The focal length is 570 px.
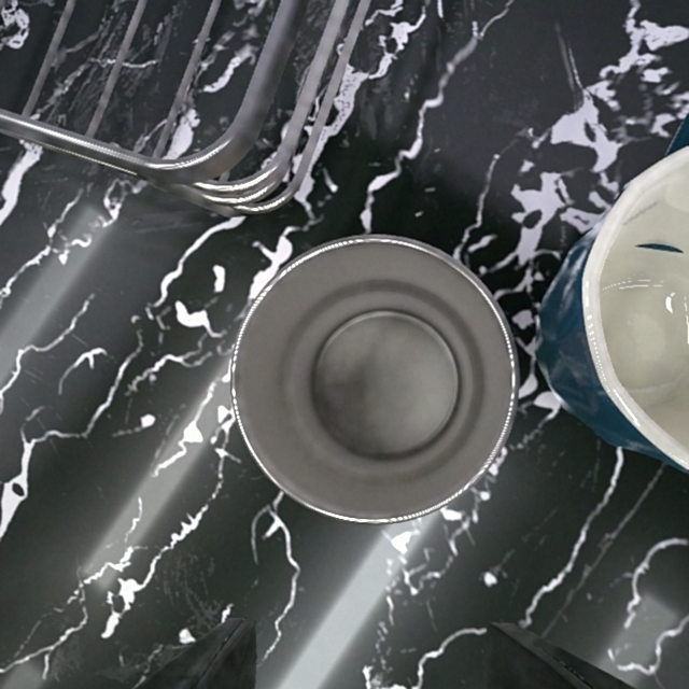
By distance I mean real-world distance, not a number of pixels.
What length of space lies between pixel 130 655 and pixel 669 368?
24.6 cm

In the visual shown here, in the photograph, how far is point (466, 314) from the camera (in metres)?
0.184

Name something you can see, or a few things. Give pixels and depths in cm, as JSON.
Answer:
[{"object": "silver wire dish rack", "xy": [221, 198], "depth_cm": 19.4}]

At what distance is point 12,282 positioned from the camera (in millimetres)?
262

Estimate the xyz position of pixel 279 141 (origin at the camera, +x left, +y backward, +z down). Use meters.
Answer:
(0.029, -0.253, -0.090)

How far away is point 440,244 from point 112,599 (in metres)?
0.205

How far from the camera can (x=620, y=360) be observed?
0.220 m

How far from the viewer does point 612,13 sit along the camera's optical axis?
0.792 ft

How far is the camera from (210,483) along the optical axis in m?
0.243

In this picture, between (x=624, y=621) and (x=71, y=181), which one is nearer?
(x=624, y=621)

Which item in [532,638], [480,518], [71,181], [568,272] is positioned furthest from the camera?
[71,181]

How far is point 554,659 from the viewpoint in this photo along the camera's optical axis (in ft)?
0.236

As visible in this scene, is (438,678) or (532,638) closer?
(532,638)

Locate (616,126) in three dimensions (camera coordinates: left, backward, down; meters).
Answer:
(-0.113, -0.237, -0.090)

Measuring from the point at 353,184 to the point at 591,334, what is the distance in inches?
5.63

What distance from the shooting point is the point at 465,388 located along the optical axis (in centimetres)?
21.7

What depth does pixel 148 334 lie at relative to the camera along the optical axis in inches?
9.93

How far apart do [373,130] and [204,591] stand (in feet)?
0.686
